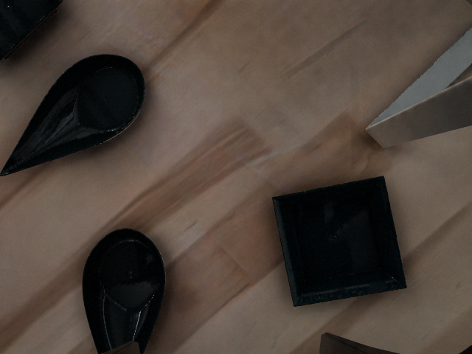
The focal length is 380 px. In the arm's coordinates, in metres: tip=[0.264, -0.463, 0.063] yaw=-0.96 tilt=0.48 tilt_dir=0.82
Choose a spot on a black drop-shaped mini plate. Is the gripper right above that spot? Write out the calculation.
Black drop-shaped mini plate: pixel (61, 130)
Spot straight below the gripper: (242, 291)
Offset right in the image ≈ -0.106 m
Offset up in the image ≈ 0.101 m
Image right, in the arm's axes = (cos(yaw), sin(yaw)) = (cos(-0.96), sin(-0.96)) = (0.574, -0.819)
Image up, in the arm's axes = (-sin(yaw), cos(yaw)) = (0.819, 0.574)
Move = offset right · image right + offset up · image up = -0.106 · (0.574, -0.819) + 0.101 · (0.819, 0.574) = (0.022, 0.145) m
Goal = tip + move = (0.264, -0.463) + (0.022, 0.145) = (0.286, -0.318) m
Distance to move = √(0.022² + 0.145²) = 0.147 m
Lined up (within 0.02 m)? 0.147 ≥ 0.02, so no
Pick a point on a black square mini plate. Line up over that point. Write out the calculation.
Black square mini plate: pixel (348, 234)
Spot straight below the gripper: (242, 291)
Offset right in the image ≈ 0.062 m
Offset up in the image ≈ 0.033 m
Image right, in the arm's axes = (cos(yaw), sin(yaw)) = (cos(-0.96), sin(-0.96)) = (0.574, -0.819)
Image up, in the arm's axes = (-sin(yaw), cos(yaw)) = (0.819, 0.574)
Move = offset right · image right + offset up · image up = 0.062 · (0.574, -0.819) + 0.033 · (0.819, 0.574) = (0.063, -0.032) m
Goal = tip + move = (0.264, -0.463) + (0.063, -0.032) = (0.327, -0.495) m
Distance to move = √(0.063² + (-0.032)²) = 0.071 m
Lined up before moving (within 0.02 m)? 0.071 ≥ 0.02, so no
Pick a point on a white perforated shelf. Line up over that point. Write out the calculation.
White perforated shelf: pixel (422, 117)
Spot straight below the gripper: (242, 291)
Offset right in the image ≈ 0.078 m
Offset up in the image ≈ 0.088 m
Image right, in the arm's axes = (cos(yaw), sin(yaw)) = (cos(-0.96), sin(-0.96)) = (0.574, -0.819)
Image up, in the arm's axes = (-sin(yaw), cos(yaw)) = (0.819, 0.574)
Move = offset right · image right + offset up · image up = 0.078 · (0.574, -0.819) + 0.088 · (0.819, 0.574) = (0.117, -0.013) m
Goal = tip + move = (0.264, -0.463) + (0.117, -0.013) = (0.381, -0.476) m
Distance to move = √(0.117² + (-0.013)²) = 0.118 m
Lined up before moving (within 0.02 m)? 0.118 ≥ 0.02, so no
